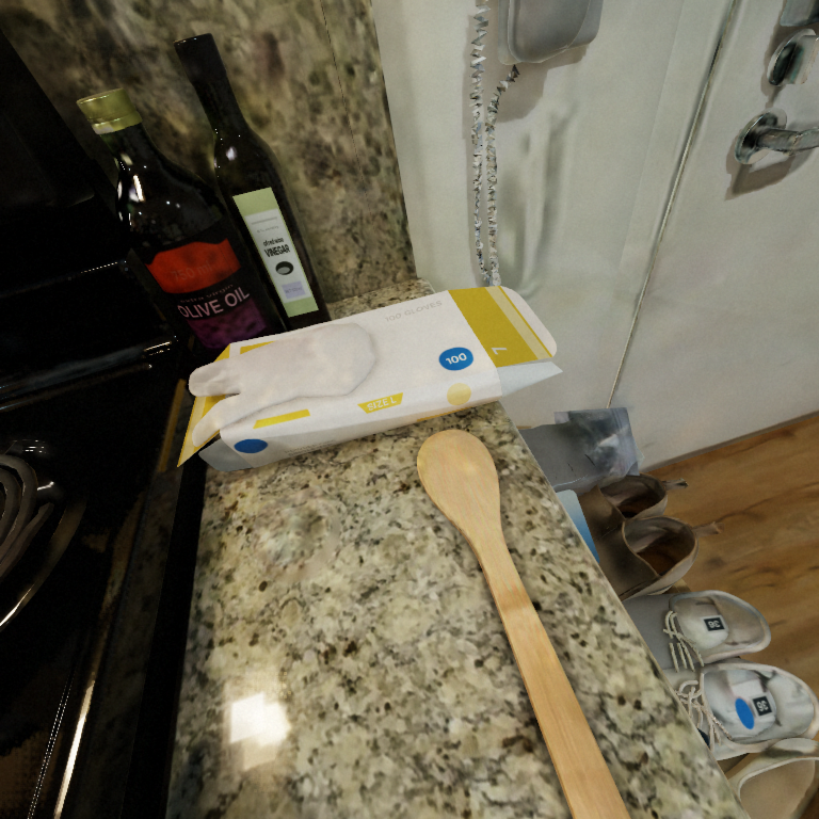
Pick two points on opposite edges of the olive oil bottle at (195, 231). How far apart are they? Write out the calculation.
Physical size ≈ 8.6 cm
Opposite edges: (139, 259), (229, 215)
Apparent size = √((229 - 139)² + (259 - 215)²) = 100 px
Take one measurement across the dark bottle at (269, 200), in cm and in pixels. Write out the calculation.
Physical size ≈ 6.2 cm
Opposite edges: (231, 215), (291, 193)
Apparent size = √((291 - 231)² + (215 - 193)²) = 64 px
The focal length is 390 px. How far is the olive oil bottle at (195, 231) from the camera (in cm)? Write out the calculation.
Distance = focal length × physical size / apparent size = 390 × 8.6 / 100 = 33.5 cm
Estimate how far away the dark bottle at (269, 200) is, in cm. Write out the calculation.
Distance = focal length × physical size / apparent size = 390 × 6.2 / 64 = 37.8 cm
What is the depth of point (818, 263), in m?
0.726
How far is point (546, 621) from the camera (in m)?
0.240
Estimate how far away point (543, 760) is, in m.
0.199
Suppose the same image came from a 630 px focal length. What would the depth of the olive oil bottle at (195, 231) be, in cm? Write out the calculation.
Distance = focal length × physical size / apparent size = 630 × 8.6 / 100 = 54.2 cm
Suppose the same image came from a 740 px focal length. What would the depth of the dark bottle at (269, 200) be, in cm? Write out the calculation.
Distance = focal length × physical size / apparent size = 740 × 6.2 / 64 = 71.7 cm
